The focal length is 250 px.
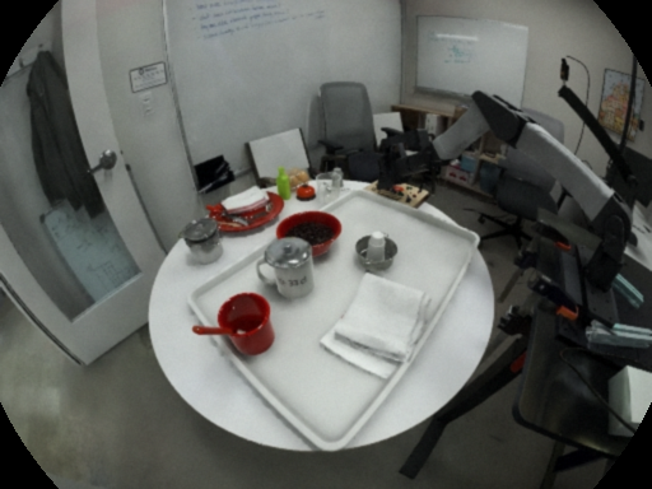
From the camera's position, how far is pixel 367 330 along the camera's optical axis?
1.332 ft

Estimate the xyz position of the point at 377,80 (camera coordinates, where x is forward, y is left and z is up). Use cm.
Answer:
(210.9, -52.0, 165.1)

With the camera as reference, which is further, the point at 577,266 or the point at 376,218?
the point at 376,218

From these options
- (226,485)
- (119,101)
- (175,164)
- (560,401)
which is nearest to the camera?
(560,401)

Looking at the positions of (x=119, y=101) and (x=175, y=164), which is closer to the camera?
(x=119, y=101)

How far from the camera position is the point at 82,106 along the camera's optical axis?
0.587 metres

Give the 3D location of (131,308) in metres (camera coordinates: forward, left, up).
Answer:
(1.155, 1.174, -0.389)

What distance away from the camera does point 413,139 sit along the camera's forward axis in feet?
2.065

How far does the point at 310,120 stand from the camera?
177.3 cm

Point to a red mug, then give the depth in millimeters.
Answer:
(257, 310), 441 millimeters

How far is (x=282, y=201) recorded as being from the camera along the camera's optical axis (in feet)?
2.652

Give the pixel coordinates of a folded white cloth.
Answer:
[237, 203]

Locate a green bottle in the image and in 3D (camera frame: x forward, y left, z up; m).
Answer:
[283,187], at (0.830, 0.146, 0.194)

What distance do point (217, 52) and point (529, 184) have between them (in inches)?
95.34

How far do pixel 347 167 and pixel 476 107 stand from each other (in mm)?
1206

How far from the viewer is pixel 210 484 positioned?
61.3 cm

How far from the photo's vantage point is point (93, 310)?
94.6 centimetres

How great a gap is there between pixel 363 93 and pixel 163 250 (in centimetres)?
184.6

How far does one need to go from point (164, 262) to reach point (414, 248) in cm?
70.0

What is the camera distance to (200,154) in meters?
1.284
